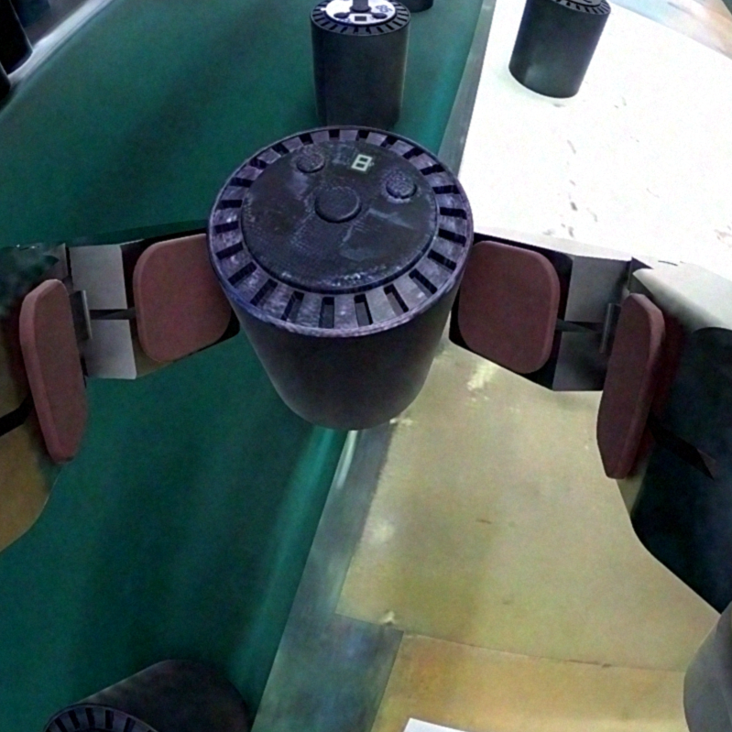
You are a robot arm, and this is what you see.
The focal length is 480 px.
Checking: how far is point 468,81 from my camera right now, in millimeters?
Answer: 315 mm.
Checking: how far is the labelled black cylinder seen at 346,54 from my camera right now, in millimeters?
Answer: 237 mm.
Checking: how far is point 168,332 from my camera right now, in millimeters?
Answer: 111 mm.
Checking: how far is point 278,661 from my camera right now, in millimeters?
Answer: 178 mm.
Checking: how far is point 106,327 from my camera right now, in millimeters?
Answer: 102 mm.
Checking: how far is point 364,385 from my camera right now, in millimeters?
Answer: 123 mm.
